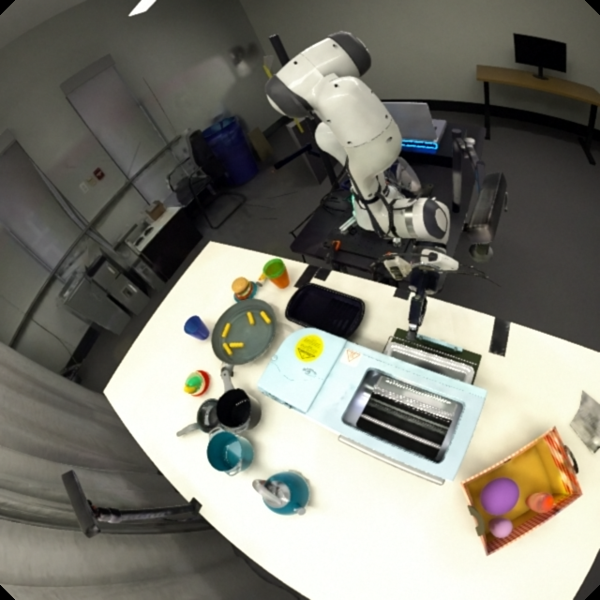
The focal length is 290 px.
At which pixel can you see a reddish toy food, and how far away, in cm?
(545,501), 31.6 cm

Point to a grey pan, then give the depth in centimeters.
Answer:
[253, 347], 91.4 centimeters

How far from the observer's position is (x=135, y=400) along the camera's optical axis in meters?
0.964

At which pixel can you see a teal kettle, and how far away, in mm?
(292, 481), 590 mm

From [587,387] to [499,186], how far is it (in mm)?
630

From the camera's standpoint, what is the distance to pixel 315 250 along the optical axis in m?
1.059

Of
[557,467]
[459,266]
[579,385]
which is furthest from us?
[459,266]

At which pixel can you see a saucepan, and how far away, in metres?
(240, 411), 0.803 metres

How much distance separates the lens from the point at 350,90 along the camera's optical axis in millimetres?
361

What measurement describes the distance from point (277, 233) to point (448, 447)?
87.95 inches

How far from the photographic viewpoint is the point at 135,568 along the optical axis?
567 mm

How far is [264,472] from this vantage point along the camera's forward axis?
0.673 meters

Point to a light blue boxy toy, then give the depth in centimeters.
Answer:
(409,442), 56.2 centimeters

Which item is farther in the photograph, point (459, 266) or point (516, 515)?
point (459, 266)

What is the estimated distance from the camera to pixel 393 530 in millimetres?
489

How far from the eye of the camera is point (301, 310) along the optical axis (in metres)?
0.937

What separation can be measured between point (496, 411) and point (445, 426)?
157mm

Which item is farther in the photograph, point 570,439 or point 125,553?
point 125,553

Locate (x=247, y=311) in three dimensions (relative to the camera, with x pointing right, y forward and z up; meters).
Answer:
(-0.190, 1.011, -0.042)

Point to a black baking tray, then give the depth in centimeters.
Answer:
(309, 307), 93.4 centimeters

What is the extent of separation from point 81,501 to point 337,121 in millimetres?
863

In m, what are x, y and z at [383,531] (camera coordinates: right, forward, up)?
(0.197, 0.495, -0.543)

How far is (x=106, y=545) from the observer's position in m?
0.545
